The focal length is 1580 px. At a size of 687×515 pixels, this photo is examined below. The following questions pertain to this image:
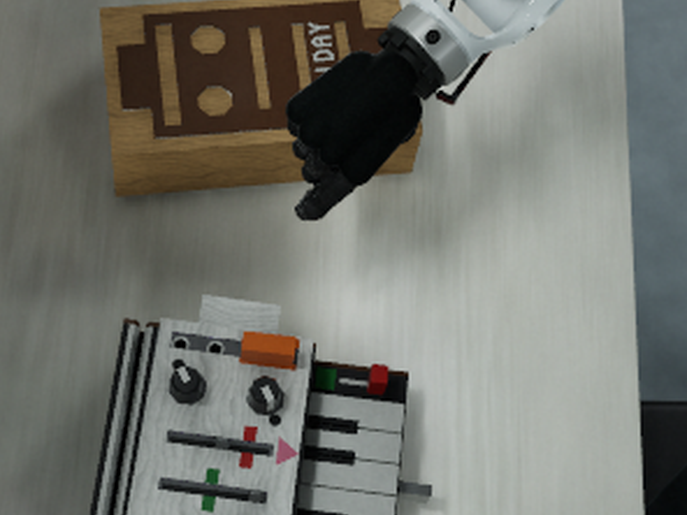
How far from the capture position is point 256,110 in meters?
1.357

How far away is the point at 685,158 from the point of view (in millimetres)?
2330

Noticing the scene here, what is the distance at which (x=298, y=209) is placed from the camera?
126.8 cm

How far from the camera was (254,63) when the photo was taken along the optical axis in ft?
4.526

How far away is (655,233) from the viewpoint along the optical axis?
2.274 m

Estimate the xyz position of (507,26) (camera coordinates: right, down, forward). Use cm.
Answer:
(12.5, -17.7, 121.1)

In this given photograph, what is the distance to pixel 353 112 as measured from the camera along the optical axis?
3.939 ft

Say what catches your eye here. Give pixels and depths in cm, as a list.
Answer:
- brown panel [321,54]: 138.6 cm
- orange connector [284,349]: 124.2 cm
- synth [333,472]: 126.3 cm
- wooden box [272,154]: 136.8 cm

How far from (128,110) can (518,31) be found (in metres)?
0.350

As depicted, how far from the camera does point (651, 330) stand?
2211mm

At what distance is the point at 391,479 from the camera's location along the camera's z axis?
4.151 ft

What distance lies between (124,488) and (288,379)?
0.508 feet

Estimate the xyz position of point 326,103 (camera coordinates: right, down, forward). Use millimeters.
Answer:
(-13, -119, 1215)
